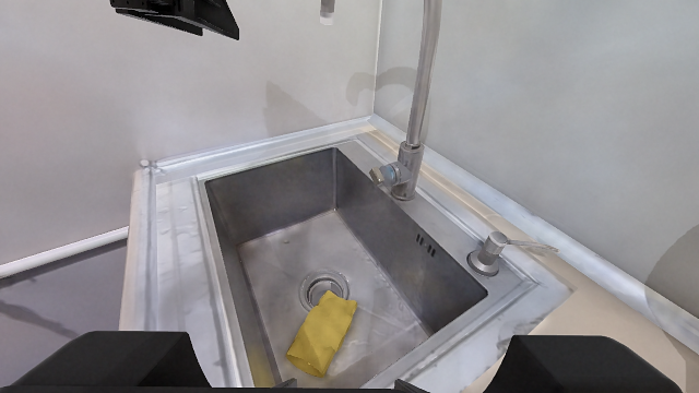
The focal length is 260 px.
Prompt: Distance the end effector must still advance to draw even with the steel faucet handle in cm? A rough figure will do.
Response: 33 centimetres

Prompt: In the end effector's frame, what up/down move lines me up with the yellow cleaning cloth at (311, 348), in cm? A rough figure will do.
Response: down by 26 centimetres

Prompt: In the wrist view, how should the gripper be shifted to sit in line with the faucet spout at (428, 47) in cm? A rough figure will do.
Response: right by 11 centimetres; up by 24 centimetres

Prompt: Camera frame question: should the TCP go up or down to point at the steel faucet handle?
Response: up

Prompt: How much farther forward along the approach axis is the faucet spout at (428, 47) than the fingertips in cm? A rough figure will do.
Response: 27 centimetres

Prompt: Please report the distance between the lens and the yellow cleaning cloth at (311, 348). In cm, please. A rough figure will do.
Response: 47 centimetres

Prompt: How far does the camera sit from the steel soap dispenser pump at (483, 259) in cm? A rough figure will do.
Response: 37 centimetres

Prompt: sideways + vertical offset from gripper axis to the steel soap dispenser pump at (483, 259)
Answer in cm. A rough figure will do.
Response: right by 20 centimetres; down by 4 centimetres

